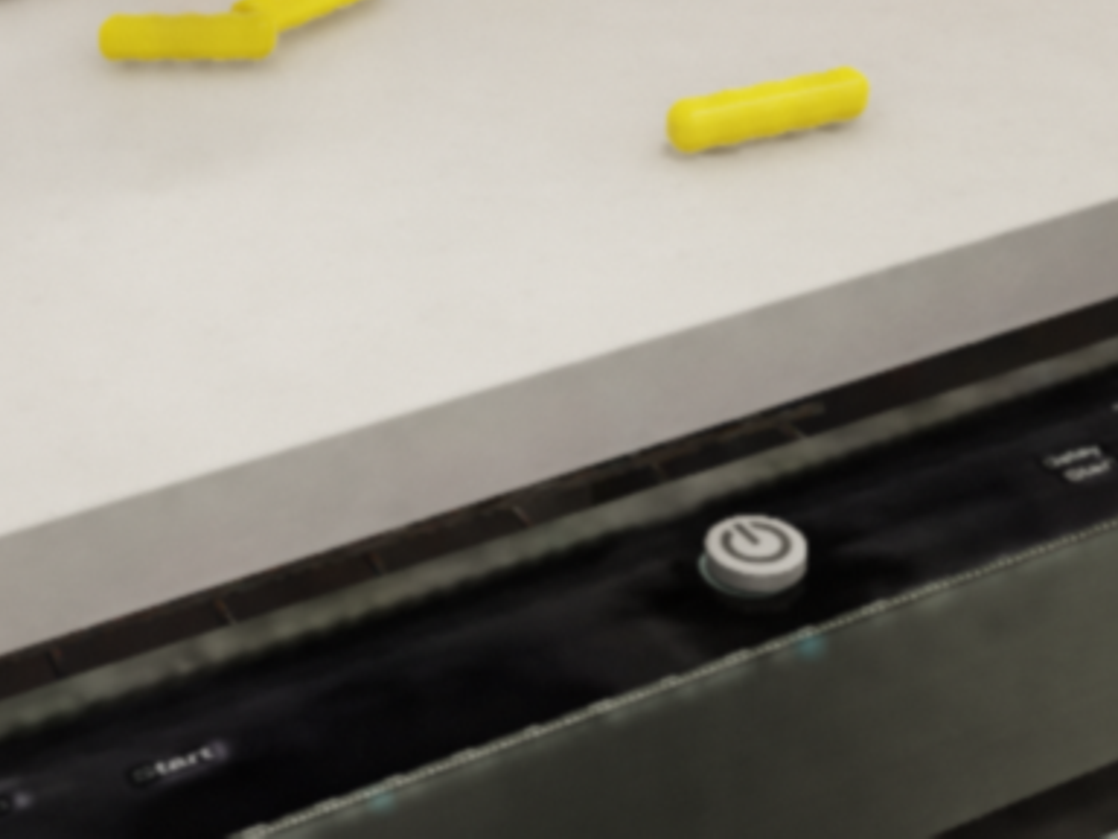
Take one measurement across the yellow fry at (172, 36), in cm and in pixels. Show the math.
True size ≈ 5.1 cm
Opposite edges: (99, 36), (275, 36)
Apparent size = 275 - 99 = 176 px
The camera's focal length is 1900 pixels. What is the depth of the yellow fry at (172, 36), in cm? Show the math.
Distance from the camera = focal length * true size / apparent size = 1900 * 5.1 / 176 = 55.1 cm
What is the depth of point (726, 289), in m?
0.392
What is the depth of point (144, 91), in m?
0.519
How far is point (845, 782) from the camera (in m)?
0.411
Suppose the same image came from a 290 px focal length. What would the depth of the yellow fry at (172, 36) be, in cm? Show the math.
Distance from the camera = focal length * true size / apparent size = 290 * 5.1 / 176 = 8.4 cm
